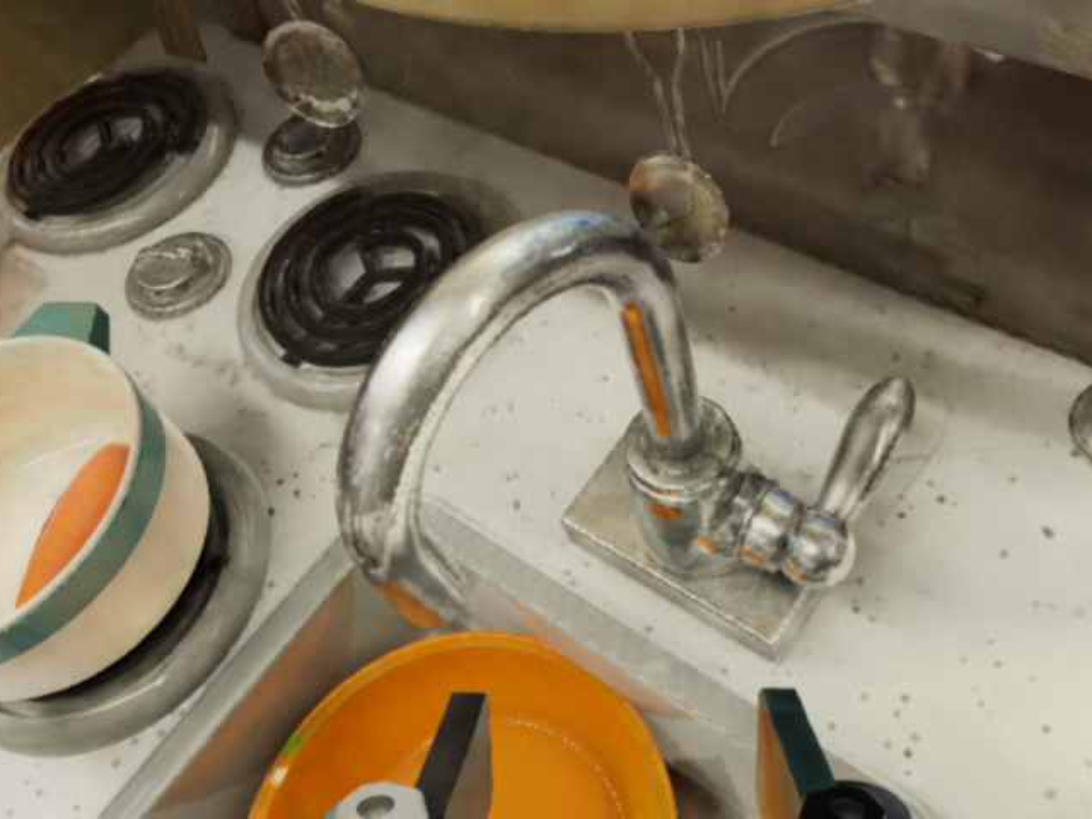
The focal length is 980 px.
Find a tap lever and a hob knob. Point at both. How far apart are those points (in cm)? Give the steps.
Tap lever: at (871, 449), depth ≈ 30.6 cm
Hob knob: at (178, 265), depth ≈ 46.3 cm
Difference in the image plane ≈ 30.2 cm
Depth difference = 46.3 − 30.6 = 15.7 cm
Distance = √(difference in the image plane² + depth difference²) = √(30.2² + 15.7²) = 34.0 cm
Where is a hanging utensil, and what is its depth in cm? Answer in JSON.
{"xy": [307, 87], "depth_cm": 42.7}
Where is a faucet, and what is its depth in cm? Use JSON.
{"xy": [418, 577], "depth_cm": 20.8}
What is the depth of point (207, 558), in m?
0.372
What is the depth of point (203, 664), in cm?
35.8
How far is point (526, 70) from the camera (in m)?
0.438
